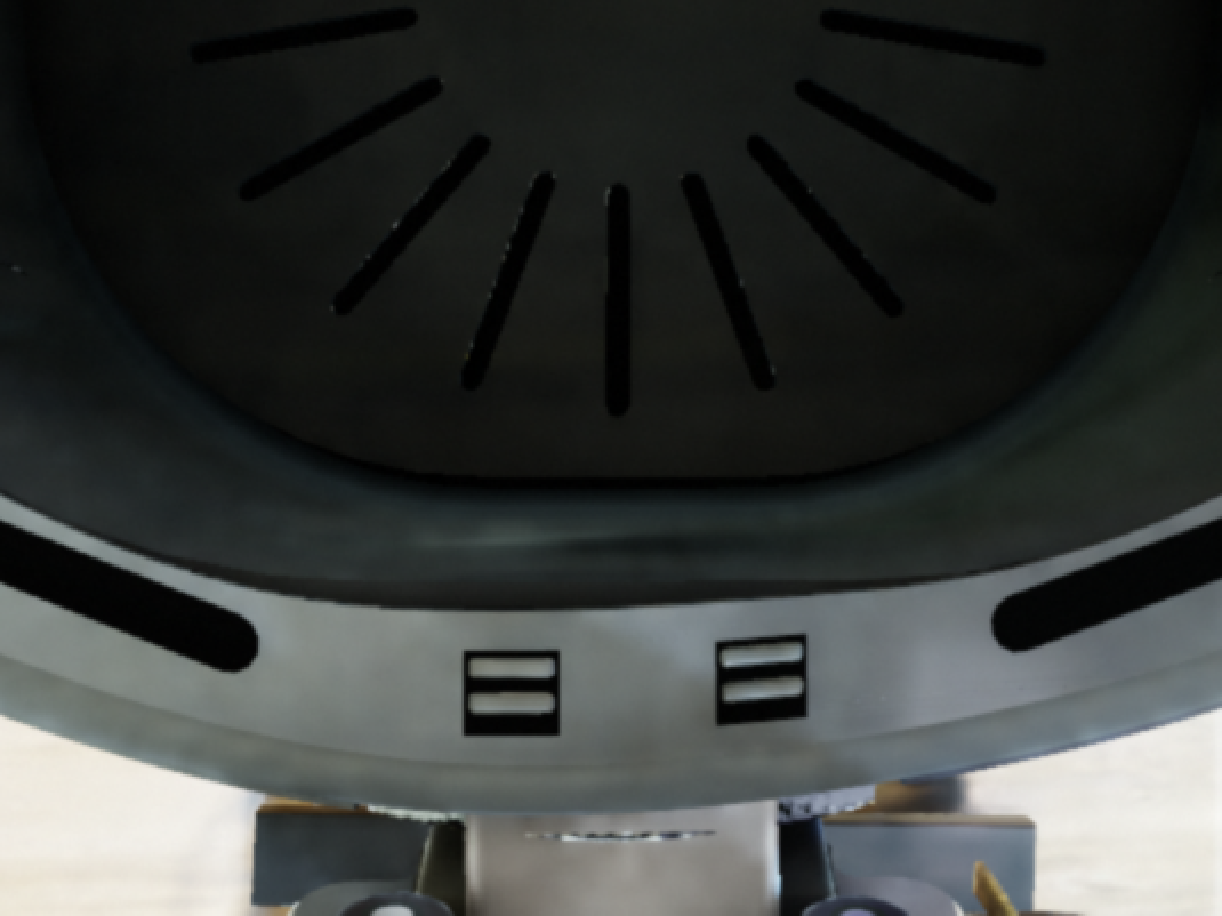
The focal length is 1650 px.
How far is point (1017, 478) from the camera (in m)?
0.23
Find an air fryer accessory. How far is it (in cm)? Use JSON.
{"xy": [624, 49], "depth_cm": 28.3}
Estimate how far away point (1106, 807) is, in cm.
146.4
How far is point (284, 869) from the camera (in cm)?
131.8
